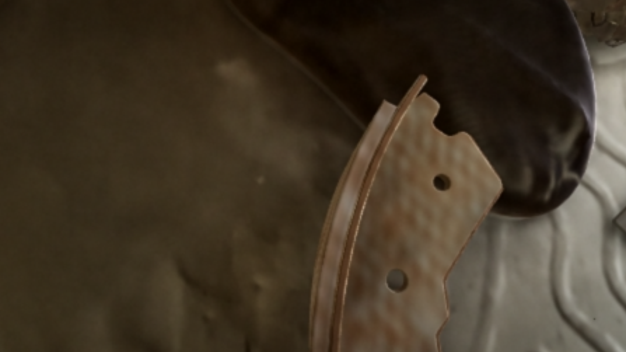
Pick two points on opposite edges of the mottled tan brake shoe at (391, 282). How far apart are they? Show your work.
True size ≈ 3.4 cm
Endpoints: (315, 260), (447, 298)
Size in the image = √((447 - 315)² + (298 - 260)²) = 137 px
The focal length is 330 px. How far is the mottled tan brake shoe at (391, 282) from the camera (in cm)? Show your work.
Depth = focal length · true size / size in the image = 330 · 3.4 / 137 = 8.2 cm
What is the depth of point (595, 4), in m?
0.120
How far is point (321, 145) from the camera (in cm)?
11.9
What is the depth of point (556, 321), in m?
0.103
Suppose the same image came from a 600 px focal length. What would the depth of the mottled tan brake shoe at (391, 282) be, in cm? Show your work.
Depth = focal length · true size / size in the image = 600 · 3.4 / 137 = 14.9 cm
